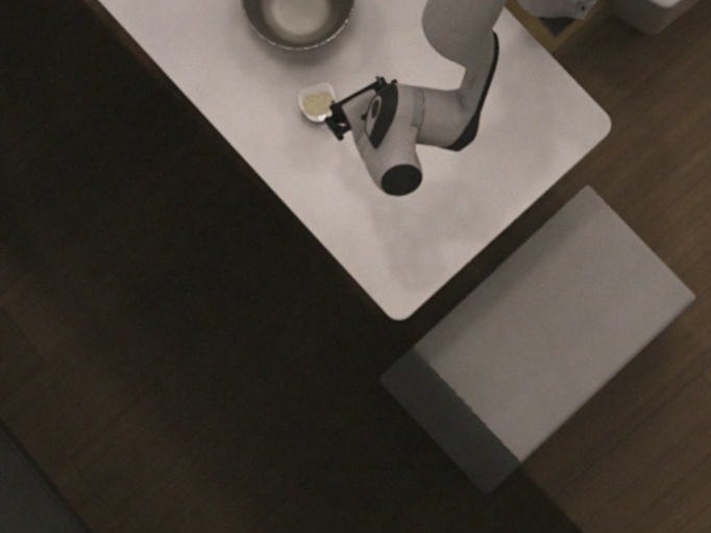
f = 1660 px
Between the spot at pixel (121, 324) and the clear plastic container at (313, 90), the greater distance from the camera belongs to the spot at pixel (121, 324).
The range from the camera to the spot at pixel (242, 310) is 3.93 m.
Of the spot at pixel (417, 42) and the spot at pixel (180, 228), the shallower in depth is the spot at pixel (417, 42).
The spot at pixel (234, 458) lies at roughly 3.90 m from the camera.
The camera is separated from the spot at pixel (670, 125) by 3.91 m.
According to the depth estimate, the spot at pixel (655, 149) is 3.91 m from the camera.
